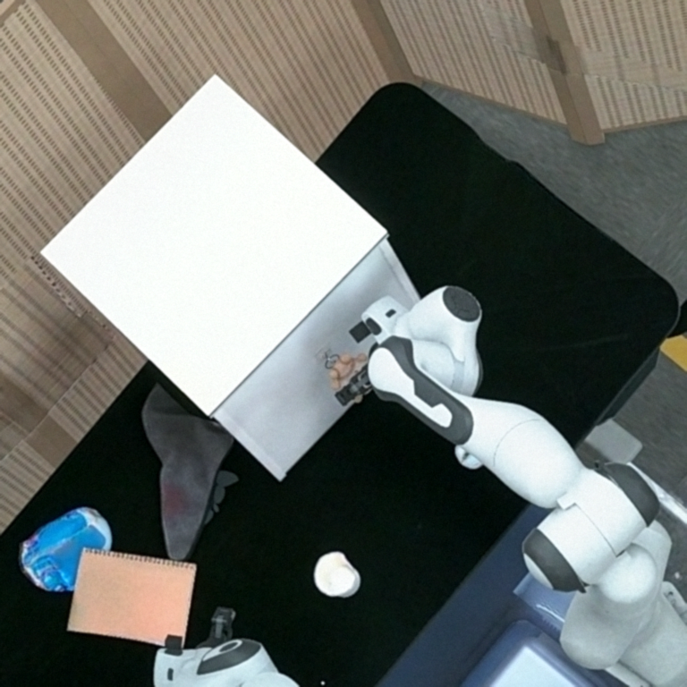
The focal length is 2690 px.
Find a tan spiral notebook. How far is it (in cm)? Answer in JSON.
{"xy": [155, 584], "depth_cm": 472.8}
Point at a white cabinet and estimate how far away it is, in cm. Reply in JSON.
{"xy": [213, 185], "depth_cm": 429.2}
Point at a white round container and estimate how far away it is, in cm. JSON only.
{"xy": [335, 572], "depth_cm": 467.9}
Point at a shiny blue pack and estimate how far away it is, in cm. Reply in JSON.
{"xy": [55, 565], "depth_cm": 476.0}
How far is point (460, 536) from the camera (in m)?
4.662
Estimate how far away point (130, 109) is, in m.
4.528
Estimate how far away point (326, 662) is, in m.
4.650
